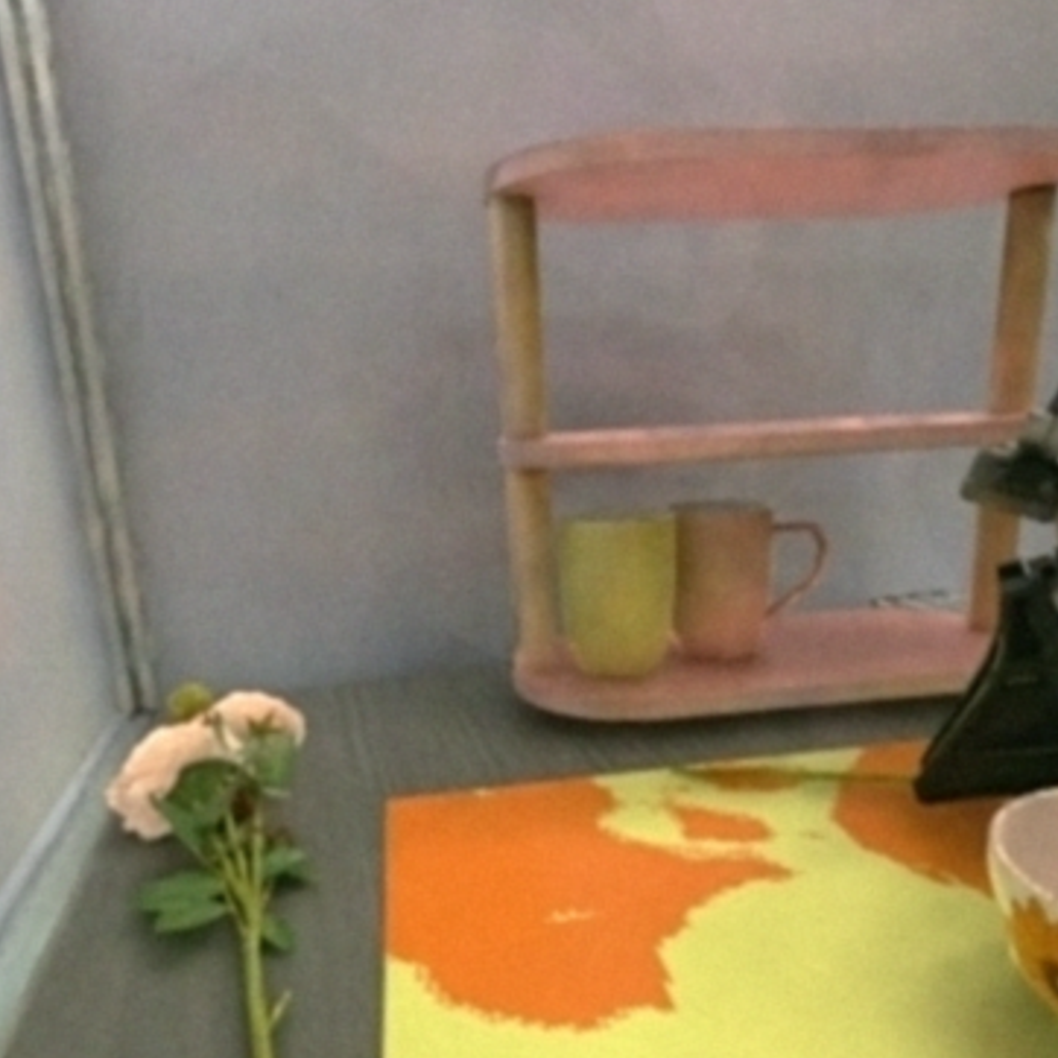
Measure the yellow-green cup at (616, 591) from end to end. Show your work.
Actual size ≈ 13.0 cm
Endpoints: (616, 509), (616, 678)
Size in the image = 678 − 509 = 169 px
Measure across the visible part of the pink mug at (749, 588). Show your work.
Actual size ≈ 11.8 cm
Endpoints: (743, 500), (754, 651)
Size in the image = √((754 − 743)² + (651 − 500)²) = 151 px
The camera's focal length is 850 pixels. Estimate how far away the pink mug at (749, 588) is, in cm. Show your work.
Distance = focal length × actual size ÷ size in the image = 850 × 11.8 ÷ 151 = 66.4 cm
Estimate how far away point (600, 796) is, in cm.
48.0
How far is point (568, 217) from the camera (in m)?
0.612
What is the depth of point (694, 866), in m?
0.404
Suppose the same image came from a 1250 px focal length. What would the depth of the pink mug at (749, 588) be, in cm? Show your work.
Distance = focal length × actual size ÷ size in the image = 1250 × 11.8 ÷ 151 = 97.7 cm
